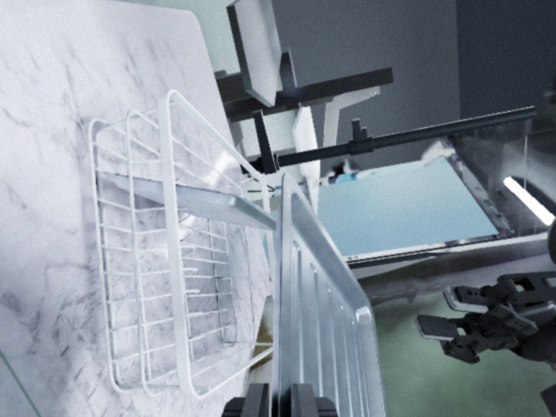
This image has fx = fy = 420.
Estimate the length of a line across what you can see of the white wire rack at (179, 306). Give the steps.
True size ~ 31.0 cm
Opposite edges: (171, 89), (198, 399)
Size in the image = sqrt((198 - 171)**2 + (399 - 89)**2) = 311 px
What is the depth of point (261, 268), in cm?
108.2
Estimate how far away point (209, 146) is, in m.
0.827
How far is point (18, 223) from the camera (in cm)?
33.1
